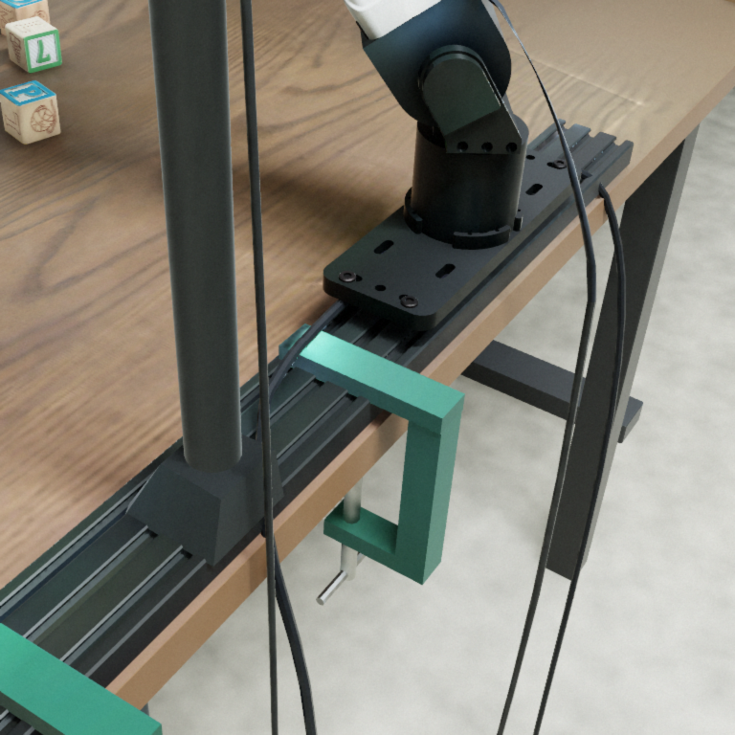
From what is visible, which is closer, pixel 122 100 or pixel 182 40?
pixel 182 40

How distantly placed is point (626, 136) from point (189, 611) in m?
0.54

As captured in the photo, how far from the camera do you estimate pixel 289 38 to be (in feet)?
3.19

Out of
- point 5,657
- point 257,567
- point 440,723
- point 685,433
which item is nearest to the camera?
point 5,657

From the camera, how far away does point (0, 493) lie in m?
0.54

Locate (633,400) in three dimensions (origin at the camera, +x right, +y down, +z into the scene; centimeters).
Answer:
(40.1, 5.0, 172.9)

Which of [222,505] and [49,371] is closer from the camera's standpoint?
[222,505]

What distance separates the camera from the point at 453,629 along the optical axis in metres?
1.42

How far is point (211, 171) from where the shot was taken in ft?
1.31

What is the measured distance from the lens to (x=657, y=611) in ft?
4.79

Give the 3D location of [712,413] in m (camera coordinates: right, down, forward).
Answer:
(0.533, 0.072, 1.769)

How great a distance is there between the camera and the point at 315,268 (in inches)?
27.75

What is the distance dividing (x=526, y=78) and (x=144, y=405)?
49.0 centimetres

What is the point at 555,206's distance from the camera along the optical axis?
0.70 metres

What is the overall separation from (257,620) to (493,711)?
306 millimetres

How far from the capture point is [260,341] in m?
0.43

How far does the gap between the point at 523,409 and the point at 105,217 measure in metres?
1.11
